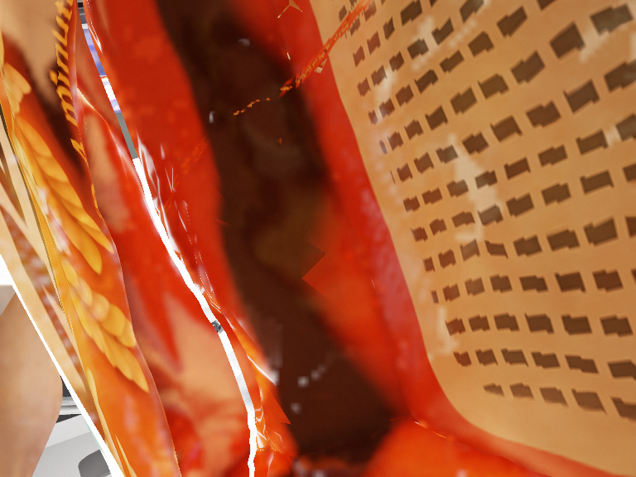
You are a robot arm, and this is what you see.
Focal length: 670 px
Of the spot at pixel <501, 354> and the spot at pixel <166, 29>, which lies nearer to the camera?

spot at pixel <501, 354>

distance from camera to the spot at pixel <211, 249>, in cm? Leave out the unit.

11.3

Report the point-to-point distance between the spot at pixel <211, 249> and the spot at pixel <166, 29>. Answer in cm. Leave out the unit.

4.0

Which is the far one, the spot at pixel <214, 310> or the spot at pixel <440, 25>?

spot at pixel <214, 310>

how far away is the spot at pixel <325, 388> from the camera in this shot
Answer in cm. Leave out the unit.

10.5

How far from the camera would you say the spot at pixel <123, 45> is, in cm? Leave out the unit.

12.3

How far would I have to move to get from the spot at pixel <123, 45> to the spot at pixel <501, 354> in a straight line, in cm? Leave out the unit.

8.8

